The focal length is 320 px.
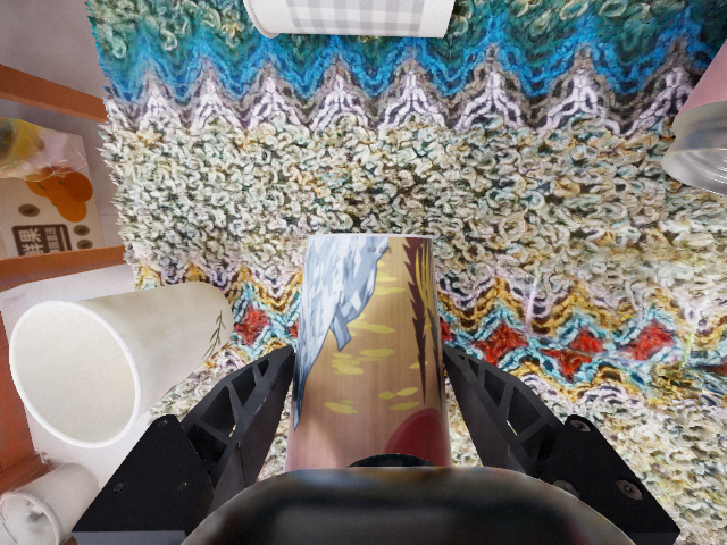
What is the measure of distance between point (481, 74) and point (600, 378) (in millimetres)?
184

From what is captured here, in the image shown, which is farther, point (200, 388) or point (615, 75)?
point (200, 388)

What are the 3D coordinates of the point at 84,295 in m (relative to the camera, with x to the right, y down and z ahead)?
(-0.999, 0.083, 1.143)

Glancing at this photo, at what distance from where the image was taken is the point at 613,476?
0.261 feet

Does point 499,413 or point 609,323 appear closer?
point 499,413

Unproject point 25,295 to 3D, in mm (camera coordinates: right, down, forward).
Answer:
(-1270, 87, 1198)

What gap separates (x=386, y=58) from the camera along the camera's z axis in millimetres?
177

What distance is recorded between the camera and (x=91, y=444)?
0.503ft

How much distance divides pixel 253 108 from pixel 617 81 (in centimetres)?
19.7

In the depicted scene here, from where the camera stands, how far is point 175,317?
0.174 meters

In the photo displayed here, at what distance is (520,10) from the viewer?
0.160 m

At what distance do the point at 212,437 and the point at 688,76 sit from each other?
0.839 feet

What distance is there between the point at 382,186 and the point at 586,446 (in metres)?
0.147

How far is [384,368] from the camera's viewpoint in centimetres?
11.7

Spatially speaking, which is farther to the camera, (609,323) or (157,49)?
(157,49)

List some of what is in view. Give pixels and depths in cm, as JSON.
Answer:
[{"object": "white paper cup", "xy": [66, 390], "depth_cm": 17.1}]

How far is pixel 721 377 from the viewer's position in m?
0.167

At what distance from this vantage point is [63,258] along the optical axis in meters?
0.683
